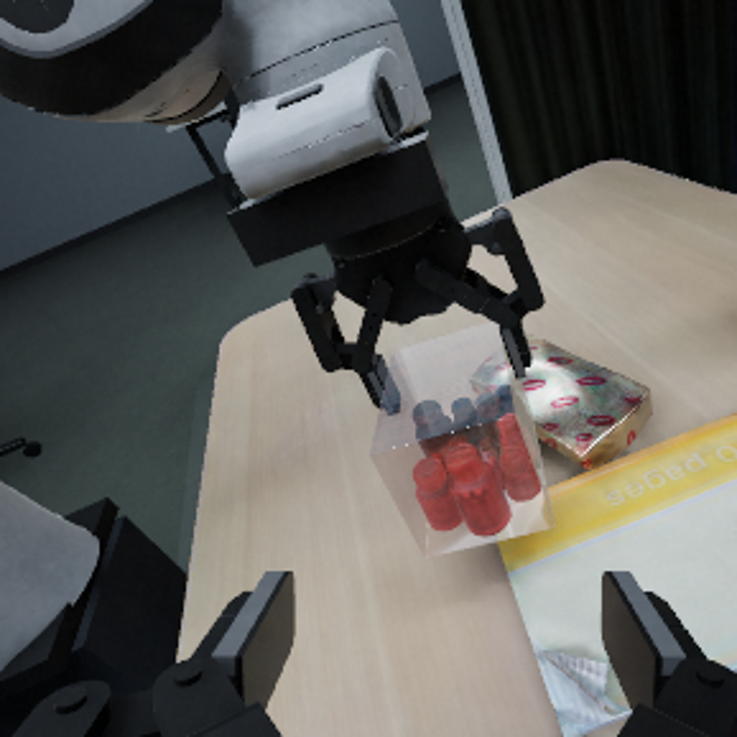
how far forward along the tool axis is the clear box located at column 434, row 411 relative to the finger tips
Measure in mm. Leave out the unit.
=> 141
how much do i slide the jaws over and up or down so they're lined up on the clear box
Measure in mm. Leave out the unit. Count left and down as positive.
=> (7, -20)
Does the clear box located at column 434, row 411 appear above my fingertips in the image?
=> yes
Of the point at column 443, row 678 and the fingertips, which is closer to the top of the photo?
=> the fingertips
